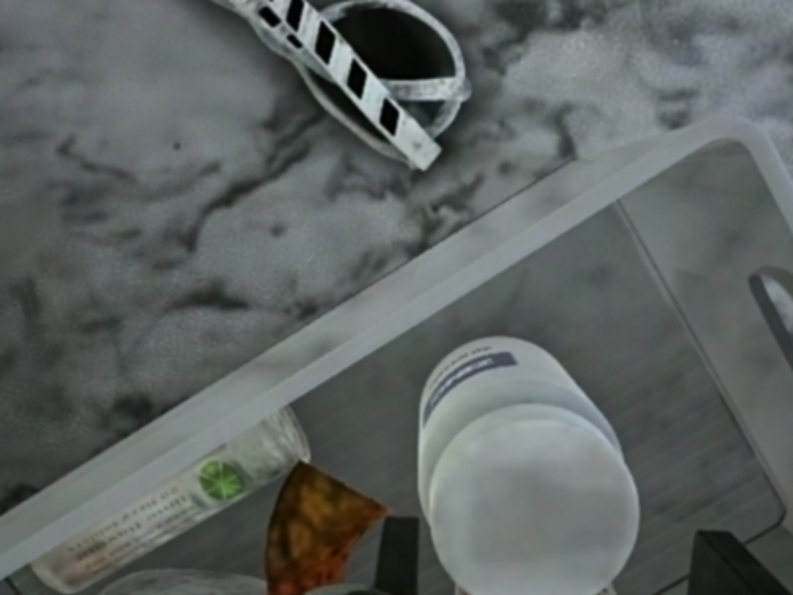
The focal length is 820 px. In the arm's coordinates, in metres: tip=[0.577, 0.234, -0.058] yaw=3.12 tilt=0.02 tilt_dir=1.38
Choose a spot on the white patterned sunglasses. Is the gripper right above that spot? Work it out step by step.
White patterned sunglasses: pixel (388, 71)
Spot straight below the gripper: (539, 535)
Offset right in the picture ≈ -0.043 m
Offset up in the picture ≈ 0.110 m
Picture right, in the arm's axes = (cos(yaw), sin(yaw)) = (cos(3.12), sin(3.12)) = (-1.000, 0.022)
Picture up, in the arm's axes = (-sin(yaw), cos(yaw)) = (-0.022, -1.000)
Move = offset right × picture right + offset up × picture up = -0.043 × (-1.000, 0.022) + 0.110 × (-0.022, -1.000) = (0.041, -0.111) m
Target = tip + move = (0.577, 0.234) + (0.041, -0.111) = (0.618, 0.123) m
Distance to move = √(0.041² + (-0.111)²) = 0.118 m
Lined up (within 0.02 m)? 0.118 ≥ 0.02, so no
